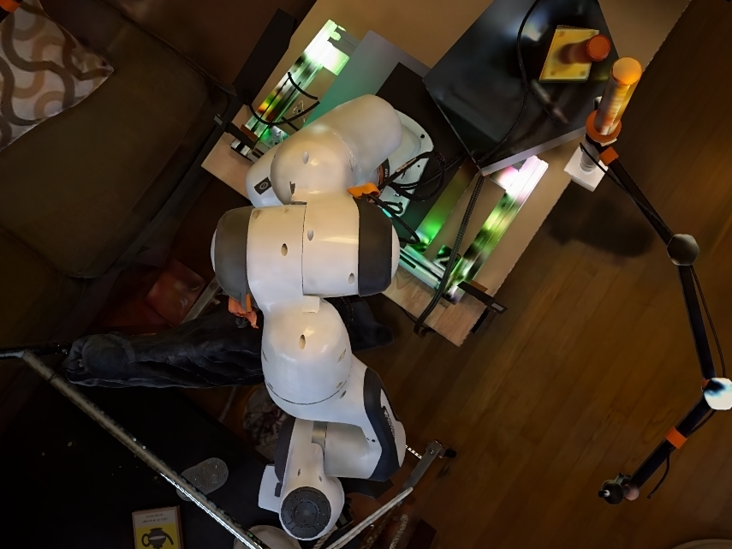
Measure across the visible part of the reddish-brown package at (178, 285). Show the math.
Actual span ≈ 14.5 cm
Endpoints: (160, 314), (190, 269)
Span in pixels = √((190 - 160)² + (314 - 269)²) = 54 px
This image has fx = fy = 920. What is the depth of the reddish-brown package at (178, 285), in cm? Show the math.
Depth = focal length · actual span / span in pixels = 920 · 14.5 / 54 = 247.0 cm
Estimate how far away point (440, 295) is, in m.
1.68
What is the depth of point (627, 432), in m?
2.35
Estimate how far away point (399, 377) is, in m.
2.42
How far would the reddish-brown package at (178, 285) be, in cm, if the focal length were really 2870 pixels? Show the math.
Depth = focal length · actual span / span in pixels = 2870 · 14.5 / 54 = 770.6 cm
